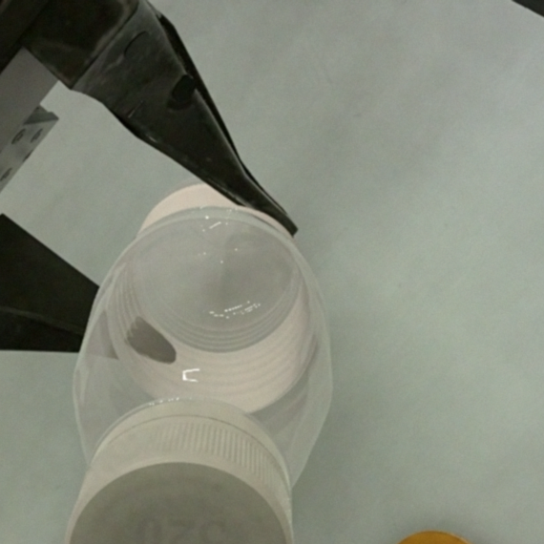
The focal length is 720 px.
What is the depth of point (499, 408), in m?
0.285
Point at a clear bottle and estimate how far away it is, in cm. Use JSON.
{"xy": [195, 330], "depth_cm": 13.0}
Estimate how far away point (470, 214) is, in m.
0.317
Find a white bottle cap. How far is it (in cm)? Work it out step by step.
Pixel: (176, 479)
Edges: (74, 505), (292, 505)
Size in the image = 292 − 74 = 218 px
True size ≈ 3.0 cm
Distance from the camera = focal length × true size / size in the image = 720 × 3.0 / 218 = 9.9 cm
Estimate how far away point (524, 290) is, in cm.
29.5
